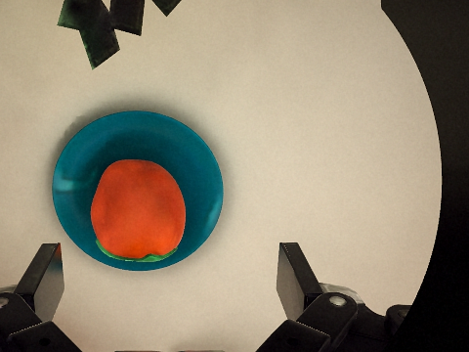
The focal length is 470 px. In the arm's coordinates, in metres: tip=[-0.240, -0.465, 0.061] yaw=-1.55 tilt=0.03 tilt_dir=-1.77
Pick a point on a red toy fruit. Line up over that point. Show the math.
Red toy fruit: pixel (138, 209)
Going straight down, the gripper lands at: (169, 207)
Error right in the image ≈ -0.015 m
Error up in the image ≈ 0.001 m
Image right, in the arm's axes = (cos(yaw), sin(yaw)) = (cos(-1.55), sin(-1.55)) = (0.021, -1.000)
Image up, in the arm's axes = (-sin(yaw), cos(yaw)) = (1.000, 0.021)
Move = error right × image right + error up × image up = -0.015 × (0.021, -1.000) + 0.001 × (1.000, 0.021) = (0.001, 0.015) m
Target = tip + move = (-0.240, -0.465) + (0.001, 0.015) = (-0.239, -0.450) m
Length of the move = √(0.001² + 0.015²) = 0.015 m
Lined up before the move (within 0.02 m)? 0.015 < 0.02, so yes
